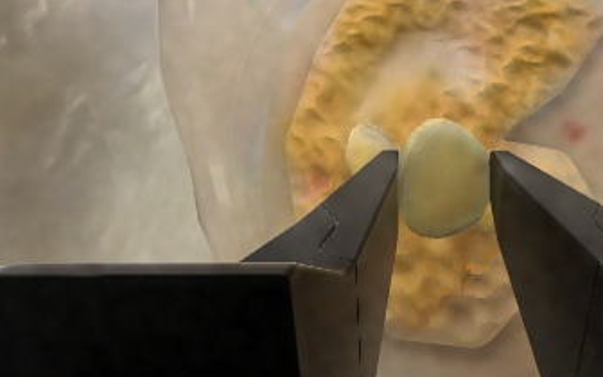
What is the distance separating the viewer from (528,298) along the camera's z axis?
79 millimetres

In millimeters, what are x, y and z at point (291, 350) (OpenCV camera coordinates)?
(1, 13, 42)

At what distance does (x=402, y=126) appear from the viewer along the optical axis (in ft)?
0.62

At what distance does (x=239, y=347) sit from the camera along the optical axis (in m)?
0.04

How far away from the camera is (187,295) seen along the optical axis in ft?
0.13

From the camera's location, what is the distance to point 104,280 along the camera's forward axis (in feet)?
0.14

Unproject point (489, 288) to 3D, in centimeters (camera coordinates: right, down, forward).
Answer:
(7.0, 3.5, 15.4)

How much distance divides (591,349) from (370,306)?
0.03 metres

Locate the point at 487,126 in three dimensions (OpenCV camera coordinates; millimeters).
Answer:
(80, -26, 169)

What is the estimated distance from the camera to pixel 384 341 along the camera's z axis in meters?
0.17

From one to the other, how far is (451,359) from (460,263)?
3.3cm

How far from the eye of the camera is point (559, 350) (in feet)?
0.23

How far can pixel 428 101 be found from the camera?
0.624 feet

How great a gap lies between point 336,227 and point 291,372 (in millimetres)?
29

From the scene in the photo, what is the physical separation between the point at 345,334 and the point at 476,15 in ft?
0.59

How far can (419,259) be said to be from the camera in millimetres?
168

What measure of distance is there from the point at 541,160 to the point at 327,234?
13.0 centimetres
